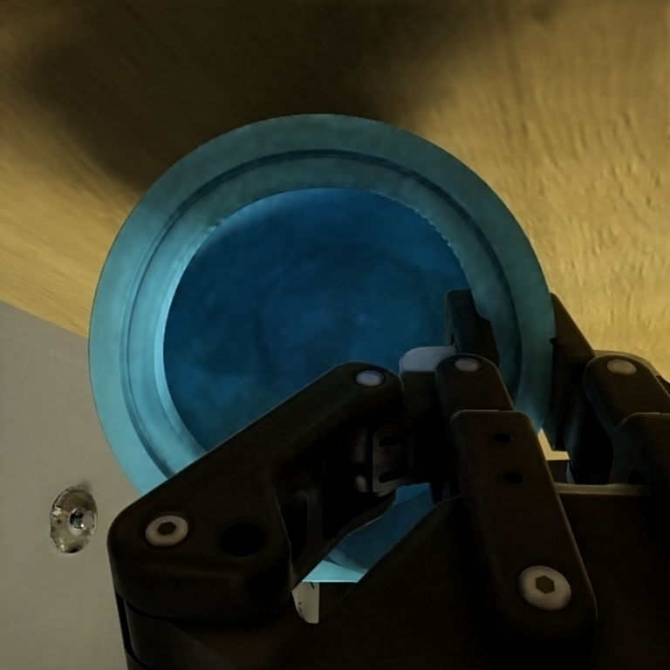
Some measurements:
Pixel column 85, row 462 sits 87.2 cm from the camera.
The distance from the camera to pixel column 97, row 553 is 87.2 cm.
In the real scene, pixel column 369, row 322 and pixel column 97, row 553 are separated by 77.2 cm, point to point.
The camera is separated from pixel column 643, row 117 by 20.0 cm.
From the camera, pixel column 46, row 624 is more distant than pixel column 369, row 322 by 56.6 cm.
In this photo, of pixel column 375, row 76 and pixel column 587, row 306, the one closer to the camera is pixel column 375, row 76.
